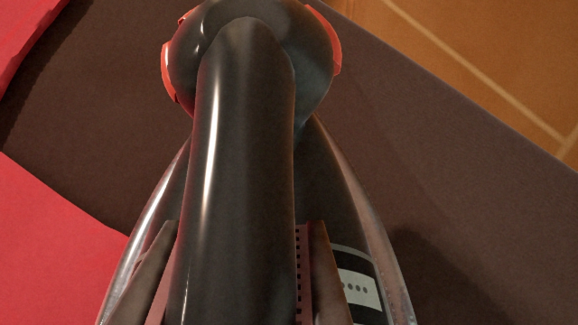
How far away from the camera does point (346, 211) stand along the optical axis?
0.601 ft

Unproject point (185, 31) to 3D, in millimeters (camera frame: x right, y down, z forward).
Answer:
(-28, -36, 160)

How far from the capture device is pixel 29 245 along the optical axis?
0.28 meters

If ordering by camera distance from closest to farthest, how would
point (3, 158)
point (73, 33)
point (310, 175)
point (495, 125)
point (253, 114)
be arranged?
point (253, 114)
point (310, 175)
point (3, 158)
point (495, 125)
point (73, 33)

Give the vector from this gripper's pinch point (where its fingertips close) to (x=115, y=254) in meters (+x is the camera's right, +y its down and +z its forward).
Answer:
(-0.071, 0.018, 0.129)

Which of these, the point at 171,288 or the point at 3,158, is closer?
the point at 171,288

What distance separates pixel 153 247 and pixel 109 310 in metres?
0.07

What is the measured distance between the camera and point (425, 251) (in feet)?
0.93

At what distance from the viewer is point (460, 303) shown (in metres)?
0.27

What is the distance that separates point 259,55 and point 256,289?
0.06 metres

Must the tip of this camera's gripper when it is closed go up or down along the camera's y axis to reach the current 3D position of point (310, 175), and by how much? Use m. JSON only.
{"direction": "up", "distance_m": 0.020}

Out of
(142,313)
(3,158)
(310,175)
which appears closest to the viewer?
(142,313)

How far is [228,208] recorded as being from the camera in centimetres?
11.4

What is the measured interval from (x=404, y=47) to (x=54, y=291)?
118.7 cm

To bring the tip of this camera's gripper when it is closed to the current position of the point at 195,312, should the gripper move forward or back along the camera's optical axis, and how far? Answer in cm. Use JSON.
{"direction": "back", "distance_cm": 4.3}

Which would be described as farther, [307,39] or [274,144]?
[307,39]

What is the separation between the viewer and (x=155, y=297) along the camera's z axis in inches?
4.49

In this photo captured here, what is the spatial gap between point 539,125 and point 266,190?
113.1cm

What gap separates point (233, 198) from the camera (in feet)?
0.38

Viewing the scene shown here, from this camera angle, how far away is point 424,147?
1.045ft

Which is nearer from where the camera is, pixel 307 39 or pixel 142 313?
pixel 142 313

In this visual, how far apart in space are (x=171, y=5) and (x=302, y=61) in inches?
10.11

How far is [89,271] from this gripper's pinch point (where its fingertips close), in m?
0.15

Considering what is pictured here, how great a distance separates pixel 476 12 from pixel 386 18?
0.885ft

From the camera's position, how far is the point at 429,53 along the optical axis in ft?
4.22

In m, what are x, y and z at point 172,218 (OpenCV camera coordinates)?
(-0.036, 0.017, 0.179)

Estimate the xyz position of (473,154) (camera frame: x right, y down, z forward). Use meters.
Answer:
(0.100, -0.004, 0.316)
